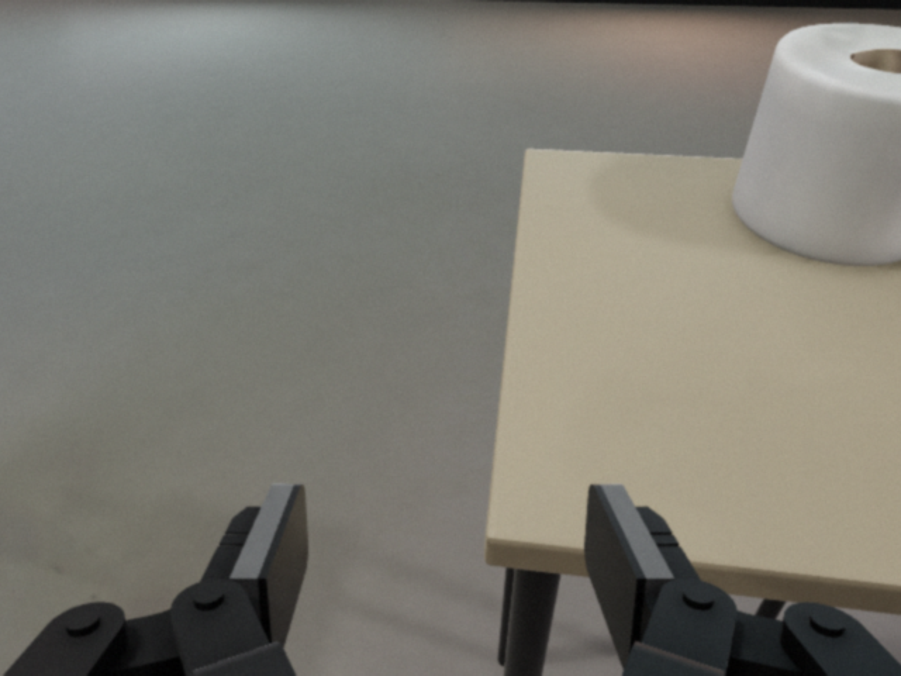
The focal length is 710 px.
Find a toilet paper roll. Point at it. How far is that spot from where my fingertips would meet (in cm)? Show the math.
Where the fingertips would meet: at (446, 520), depth ≈ 16.3 cm
Toilet paper roll: at (877, 121), depth ≈ 36.4 cm
Ahead = object depth − fingertip depth = 36.4 − 16.3 = 20.1 cm
Right of the fingertips ≈ 22.7 cm
Down from the fingertips ≈ -15.3 cm
Distance = √(ahead² + right² + down²) = √(20.1² + 22.7² + (-15.3)²) = 34.0 cm
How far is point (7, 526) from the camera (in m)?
1.243
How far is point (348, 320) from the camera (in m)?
1.654
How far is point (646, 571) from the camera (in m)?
0.127
